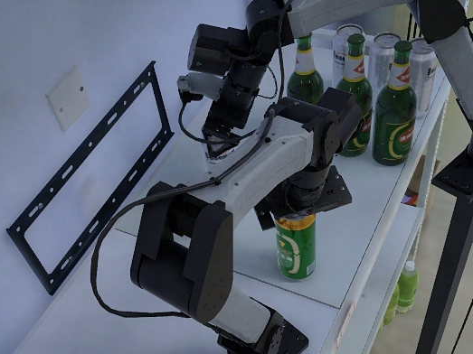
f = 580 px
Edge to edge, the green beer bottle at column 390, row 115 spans 7.5 cm.
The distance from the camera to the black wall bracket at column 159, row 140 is 132.2 cm.
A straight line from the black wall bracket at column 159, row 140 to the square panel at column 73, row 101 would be 33.1 cm long.
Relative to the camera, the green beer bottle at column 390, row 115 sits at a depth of 107.3 cm.
